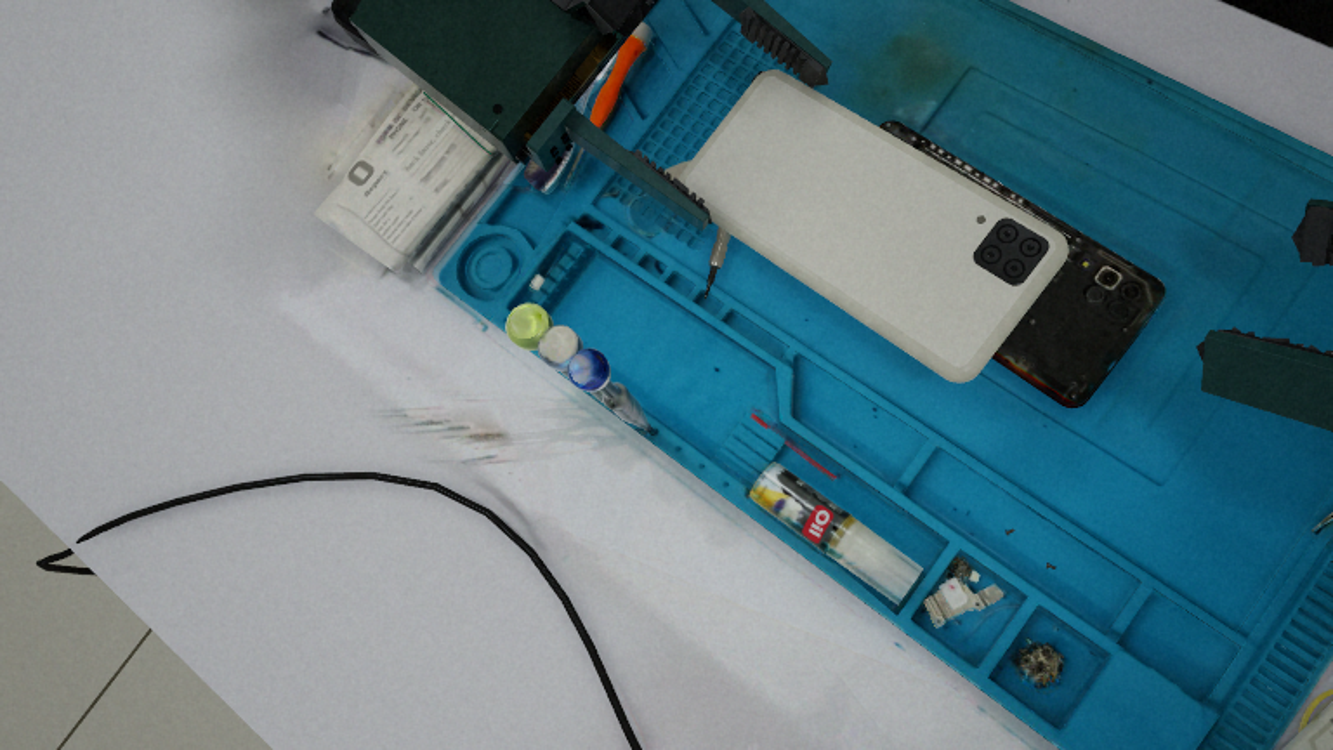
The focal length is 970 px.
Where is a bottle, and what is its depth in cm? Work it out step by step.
Pixel: (886, 575)
Opposite edges: (758, 477), (911, 586)
Apparent size = √((911 - 758)² + (586 - 477)²) = 188 px
True size ≈ 8.4 cm
Distance from the camera = focal length · true size / apparent size = 970 · 8.4 / 188 = 43.3 cm
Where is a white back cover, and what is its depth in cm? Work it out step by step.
Pixel: (813, 197)
Opposite edges: (723, 119), (1020, 317)
Apparent size = √((1020 - 723)² + (317 - 119)²) = 357 px
True size ≈ 16.5 cm
Distance from the camera = focal length · true size / apparent size = 970 · 16.5 / 357 = 44.8 cm
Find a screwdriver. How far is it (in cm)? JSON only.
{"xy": [525, 325], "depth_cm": 38.3}
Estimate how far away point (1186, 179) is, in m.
0.478
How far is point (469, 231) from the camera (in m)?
0.550
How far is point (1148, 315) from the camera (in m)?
0.455
